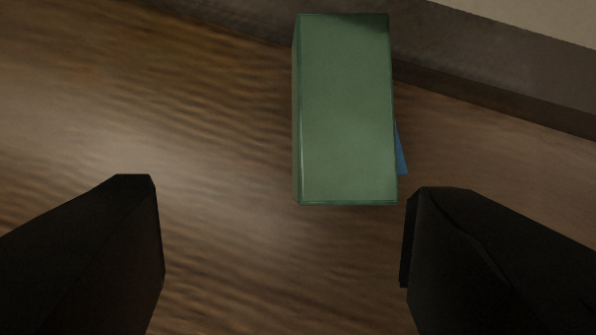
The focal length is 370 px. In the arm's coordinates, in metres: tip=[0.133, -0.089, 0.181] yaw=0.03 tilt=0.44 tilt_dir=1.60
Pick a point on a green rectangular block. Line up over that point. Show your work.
Green rectangular block: pixel (335, 100)
Going straight down, the gripper lands at: (276, 204)
Offset right in the image ≈ 0.017 m
Offset up in the image ≈ 0.035 m
Image right, in the arm's axes = (cos(yaw), sin(yaw)) = (cos(0.03), sin(0.03)) = (1.000, 0.030)
Image up, in the arm's axes = (-sin(yaw), cos(yaw)) = (-0.030, 1.000)
Move = offset right × image right + offset up × image up = 0.017 × (1.000, 0.030) + 0.035 × (-0.030, 1.000) = (0.016, 0.036) m
Goal = tip + move = (0.133, -0.089) + (0.016, 0.036) = (0.149, -0.053) m
Distance to move = √(0.016² + 0.036²) = 0.039 m
Lined up to begin with (within 0.02 m)? 0.039 ≥ 0.02, so no
